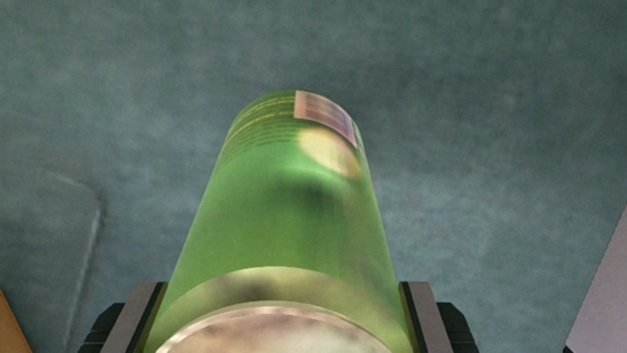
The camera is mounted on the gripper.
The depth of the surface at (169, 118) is 28.4 centimeters.
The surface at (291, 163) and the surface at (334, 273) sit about 5.1 centimeters from each other.
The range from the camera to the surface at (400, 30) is 26.8 centimeters.
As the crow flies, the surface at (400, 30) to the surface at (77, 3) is 15.3 centimeters.
